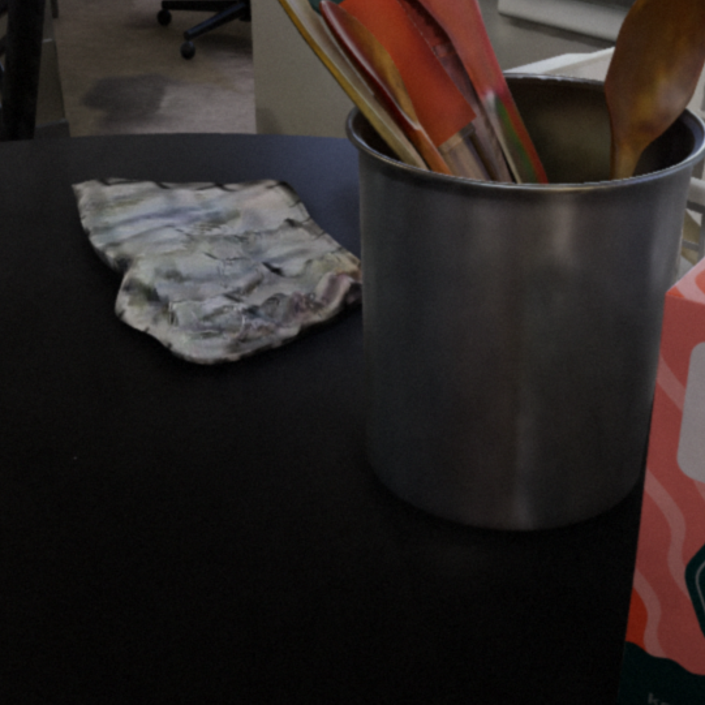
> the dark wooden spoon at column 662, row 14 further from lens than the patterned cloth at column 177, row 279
No
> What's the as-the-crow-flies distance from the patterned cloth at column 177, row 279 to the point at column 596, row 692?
14.3 inches
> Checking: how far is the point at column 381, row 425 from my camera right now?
21.4 inches
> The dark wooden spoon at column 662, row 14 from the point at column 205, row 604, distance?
11.8 inches
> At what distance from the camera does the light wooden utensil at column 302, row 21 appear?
17.8 inches
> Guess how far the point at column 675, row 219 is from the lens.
19.3 inches
